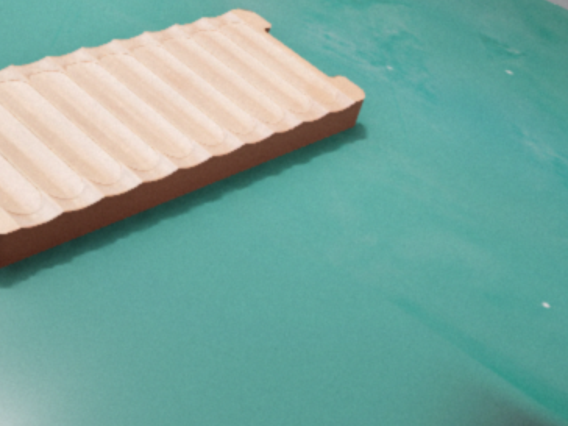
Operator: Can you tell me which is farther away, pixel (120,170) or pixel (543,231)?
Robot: Pixel (543,231).
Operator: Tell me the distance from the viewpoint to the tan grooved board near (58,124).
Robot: Around 0.358 meters.
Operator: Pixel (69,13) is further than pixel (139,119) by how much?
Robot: Around 0.068 meters.
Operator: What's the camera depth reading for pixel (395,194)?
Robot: Around 0.398 meters.
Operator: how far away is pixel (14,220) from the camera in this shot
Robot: Around 0.313 meters.
